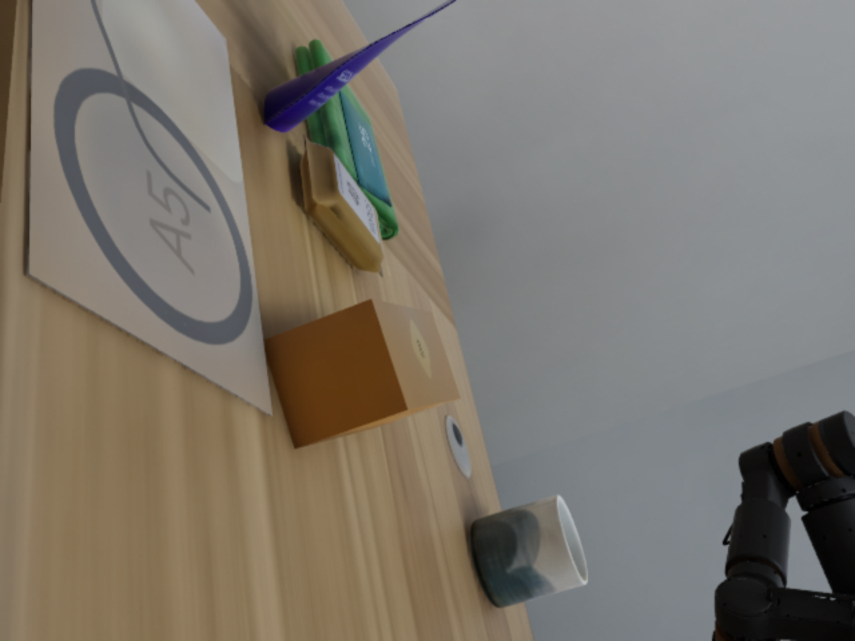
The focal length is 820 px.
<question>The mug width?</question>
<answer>roughly 3.5 inches</answer>
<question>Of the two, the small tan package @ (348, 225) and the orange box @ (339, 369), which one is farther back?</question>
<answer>the small tan package</answer>
